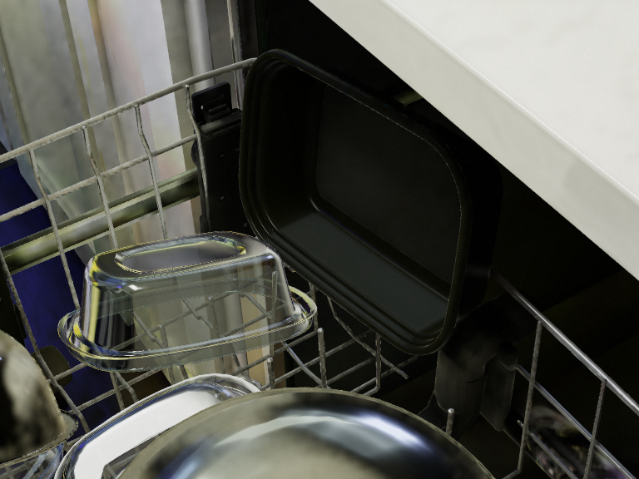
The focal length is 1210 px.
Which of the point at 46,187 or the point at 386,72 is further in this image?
the point at 46,187

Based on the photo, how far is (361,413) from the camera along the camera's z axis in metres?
0.68

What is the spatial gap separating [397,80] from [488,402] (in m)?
0.32

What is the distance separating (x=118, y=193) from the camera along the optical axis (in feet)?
4.21

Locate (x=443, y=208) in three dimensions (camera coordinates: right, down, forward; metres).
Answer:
(0.080, -0.020, 0.786)

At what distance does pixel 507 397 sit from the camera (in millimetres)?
827

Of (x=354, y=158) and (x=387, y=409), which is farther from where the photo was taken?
(x=354, y=158)

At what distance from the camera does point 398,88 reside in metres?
1.03

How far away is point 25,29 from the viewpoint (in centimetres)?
138.0

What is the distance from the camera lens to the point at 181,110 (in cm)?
99.5

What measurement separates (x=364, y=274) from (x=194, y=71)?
252 millimetres

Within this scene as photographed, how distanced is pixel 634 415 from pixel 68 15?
0.76 m

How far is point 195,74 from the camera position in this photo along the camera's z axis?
0.97 metres

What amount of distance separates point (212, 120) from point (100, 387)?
773 mm

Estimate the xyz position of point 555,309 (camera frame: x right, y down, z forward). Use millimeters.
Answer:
(271, 81, 1389)

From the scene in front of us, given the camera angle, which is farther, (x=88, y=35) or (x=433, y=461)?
(x=88, y=35)

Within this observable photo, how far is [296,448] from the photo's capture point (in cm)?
64.6
